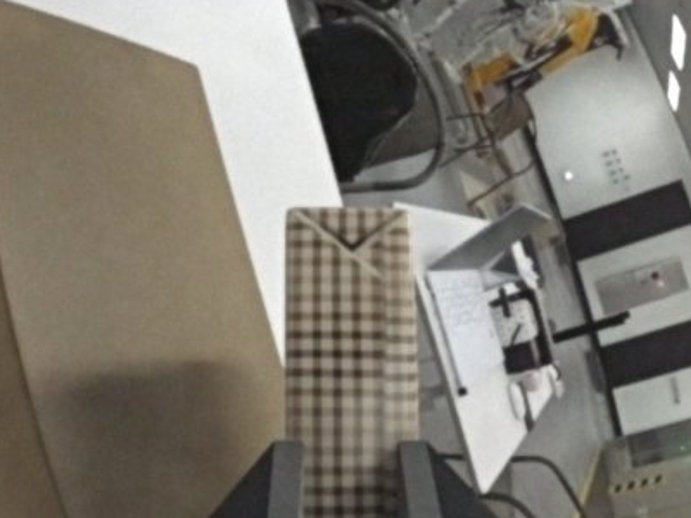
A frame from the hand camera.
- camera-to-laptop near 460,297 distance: 128.8 centimetres.
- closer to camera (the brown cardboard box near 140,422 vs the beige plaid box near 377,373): The beige plaid box.
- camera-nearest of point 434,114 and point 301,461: Point 301,461.
